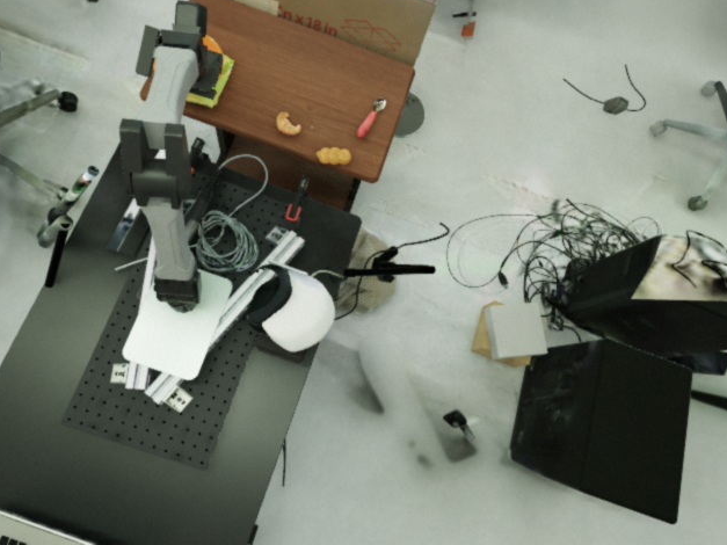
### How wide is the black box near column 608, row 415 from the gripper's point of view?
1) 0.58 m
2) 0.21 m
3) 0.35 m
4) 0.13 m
1

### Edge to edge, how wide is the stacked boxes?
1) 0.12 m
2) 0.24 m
2

